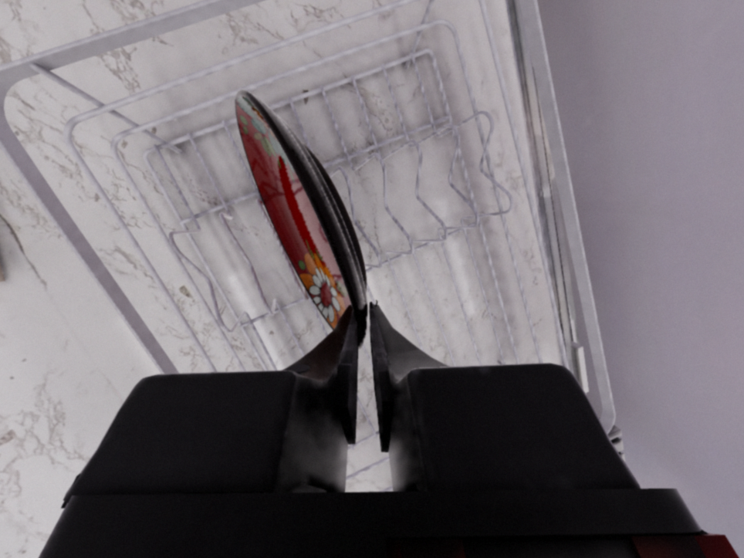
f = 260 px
(1) Can you confirm the white dish rack near [235, 0] lies to the right of the end effector? Yes or no?
Solution: No
(2) After going 20 centimetres forward, am I still short of the white dish rack near [235, 0]? Yes or no?
Solution: No
